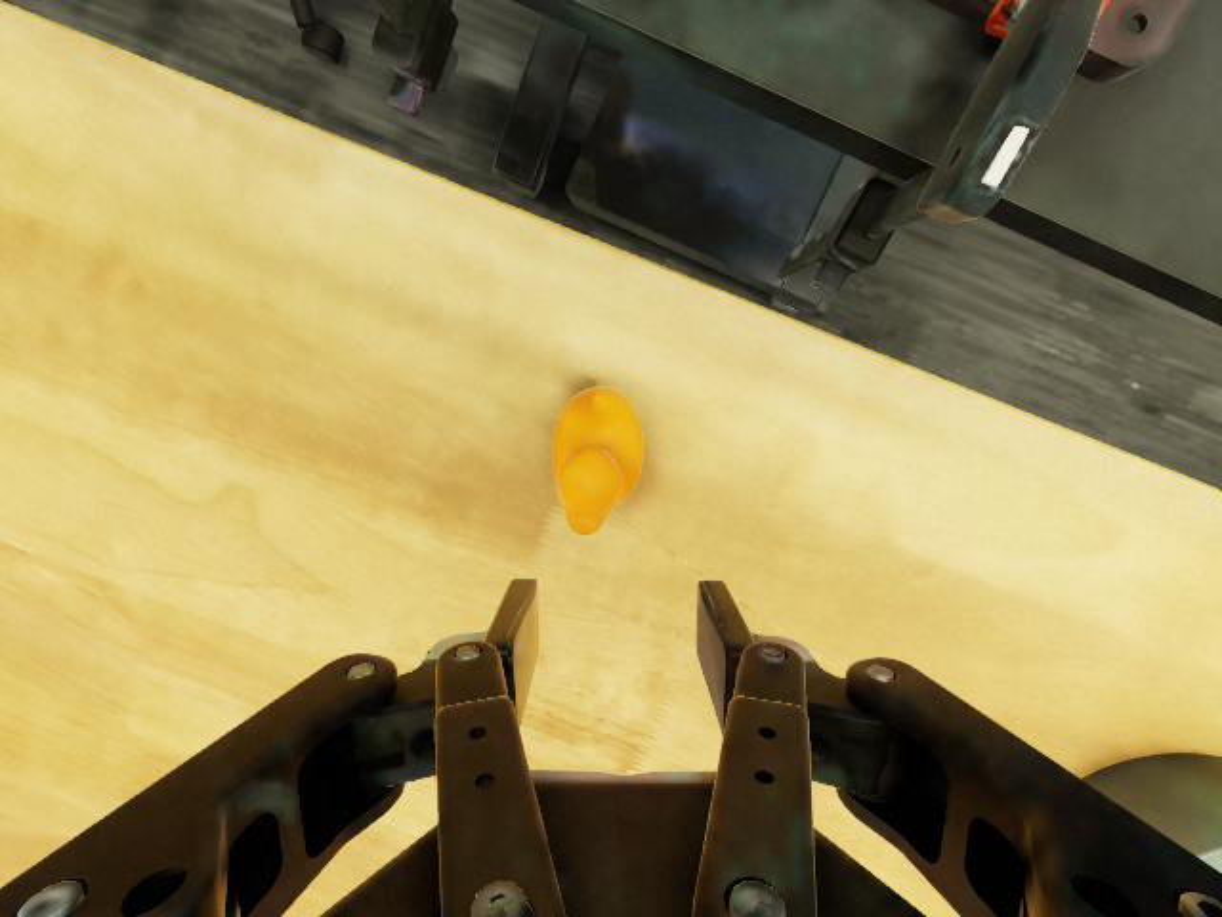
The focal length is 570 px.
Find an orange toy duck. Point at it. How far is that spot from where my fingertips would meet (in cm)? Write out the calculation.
Where the fingertips would meet: at (617, 610), depth: about 15.8 cm
Orange toy duck: at (587, 423), depth: about 21.6 cm
Forward = object depth - fingertip depth = 21.6 - 15.8 = 5.8 cm
Right of the fingertips: about -1.1 cm
Down from the fingertips: about -5.5 cm
Straight-line distance = sqrt(forward^2 + right^2 + down^2) = sqrt(5.8^2 + (-1.1)^2 + (-5.5)^2) = 8.1 cm
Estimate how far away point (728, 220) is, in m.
0.82
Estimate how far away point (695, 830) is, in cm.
7.3
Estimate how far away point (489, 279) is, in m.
0.23
